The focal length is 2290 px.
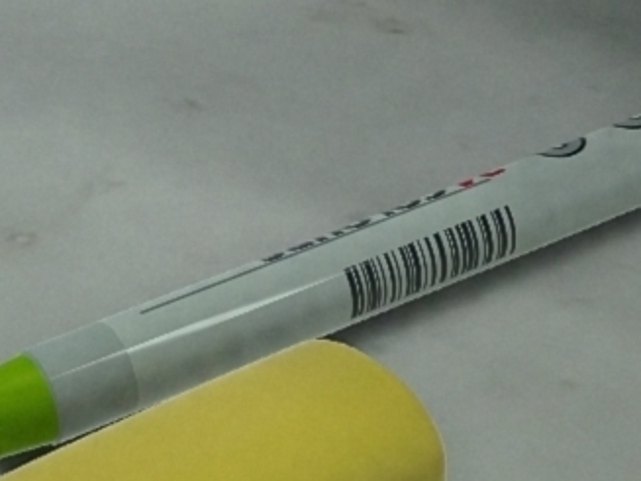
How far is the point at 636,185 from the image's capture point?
0.269m

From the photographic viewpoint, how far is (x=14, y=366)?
0.769 feet

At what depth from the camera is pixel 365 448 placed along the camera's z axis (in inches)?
8.32

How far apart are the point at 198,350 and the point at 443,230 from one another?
0.108ft

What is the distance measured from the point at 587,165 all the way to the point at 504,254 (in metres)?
0.015

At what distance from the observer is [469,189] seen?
0.854ft

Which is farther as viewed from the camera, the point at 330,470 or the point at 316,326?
the point at 316,326

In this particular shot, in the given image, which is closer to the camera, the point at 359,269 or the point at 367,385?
the point at 367,385

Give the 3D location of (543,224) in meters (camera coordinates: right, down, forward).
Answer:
(0.026, -0.002, 0.263)

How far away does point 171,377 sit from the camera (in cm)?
24.0

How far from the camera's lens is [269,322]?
0.803ft

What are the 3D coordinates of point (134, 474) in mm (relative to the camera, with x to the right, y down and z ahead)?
(-17, 21, 206)

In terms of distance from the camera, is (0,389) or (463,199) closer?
(0,389)

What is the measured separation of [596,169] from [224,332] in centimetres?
5.2

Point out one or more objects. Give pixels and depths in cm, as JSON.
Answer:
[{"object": "white pen", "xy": [404, 260], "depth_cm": 25.3}, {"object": "yellow pen cap", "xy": [332, 452], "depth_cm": 21.0}]

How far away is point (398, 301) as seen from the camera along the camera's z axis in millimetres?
255

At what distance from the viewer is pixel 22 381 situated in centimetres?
23.3
